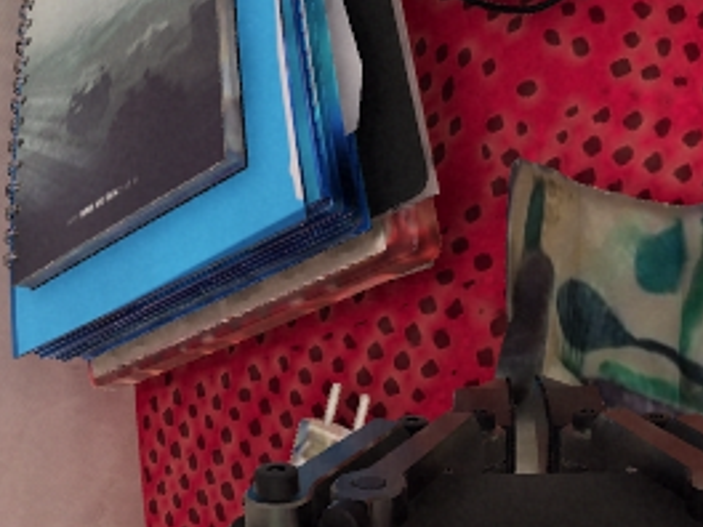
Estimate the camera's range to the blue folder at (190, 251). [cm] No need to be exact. 34 cm.
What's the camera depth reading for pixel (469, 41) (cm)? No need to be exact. 37 cm.
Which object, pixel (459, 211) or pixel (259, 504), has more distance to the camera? Pixel (459, 211).
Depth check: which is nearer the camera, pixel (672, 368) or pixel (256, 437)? Pixel (672, 368).
